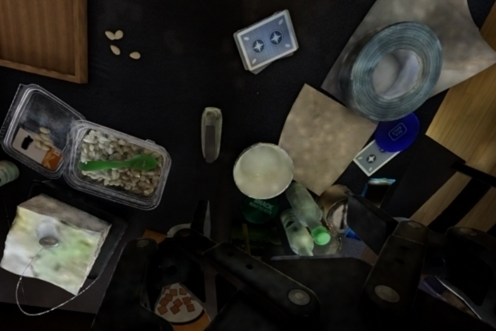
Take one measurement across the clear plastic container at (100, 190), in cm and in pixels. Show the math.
True span ≈ 18.9 cm
Edge pixels: (65, 150), (165, 181)
Span in pixels = √((165 − 65)² + (181 − 150)²) = 105 px
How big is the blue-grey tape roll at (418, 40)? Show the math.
True span ≈ 15.8 cm
Edge pixels: (378, 27), (403, 116)
Span in pixels = √((403 − 378)² + (116 − 27)²) = 92 px
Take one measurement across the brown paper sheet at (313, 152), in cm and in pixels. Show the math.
True span ≈ 17.9 cm
Edge pixels: (297, 181), (341, 104)
Span in pixels = √((341 − 297)² + (181 − 104)²) = 89 px
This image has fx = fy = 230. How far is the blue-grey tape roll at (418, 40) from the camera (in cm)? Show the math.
Distance = focal length × true span ÷ span in pixels = 230 × 15.8 ÷ 92 = 39.5 cm
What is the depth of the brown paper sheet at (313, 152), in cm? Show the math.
Distance = focal length × true span ÷ span in pixels = 230 × 17.9 ÷ 89 = 46.3 cm
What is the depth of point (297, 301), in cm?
6.4
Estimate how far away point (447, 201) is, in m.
1.40
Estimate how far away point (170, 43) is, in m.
0.41
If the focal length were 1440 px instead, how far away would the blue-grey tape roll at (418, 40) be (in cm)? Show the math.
Distance = focal length × true span ÷ span in pixels = 1440 × 15.8 ÷ 92 = 247.3 cm
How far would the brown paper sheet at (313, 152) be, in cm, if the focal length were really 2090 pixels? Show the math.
Distance = focal length × true span ÷ span in pixels = 2090 × 17.9 ÷ 89 = 420.3 cm
